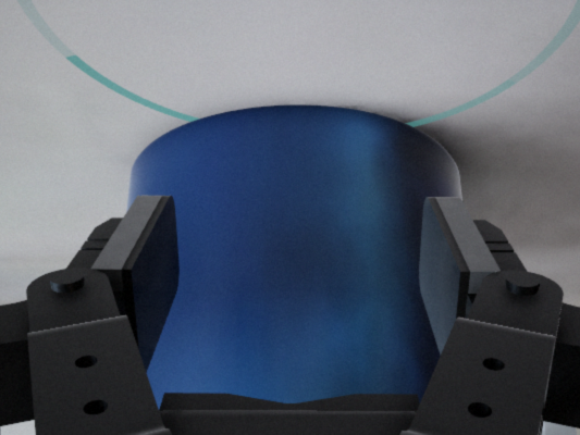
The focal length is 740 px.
Q: Tell me how far into the scene the spot at pixel (225, 414) sits, measured from the camera.
A. 0.322 metres
B. 0.085 metres
C. 0.133 metres
D. 0.207 metres
A: B. 0.085 metres
Q: From the camera, how far is the spot at pixel (241, 62)?
A. 0.177 metres
B. 0.105 metres
A: A. 0.177 metres
Q: The spot at pixel (365, 232) — depth?
A. 0.086 metres
B. 0.125 metres
C. 0.268 metres
D. 0.183 metres
A: D. 0.183 metres
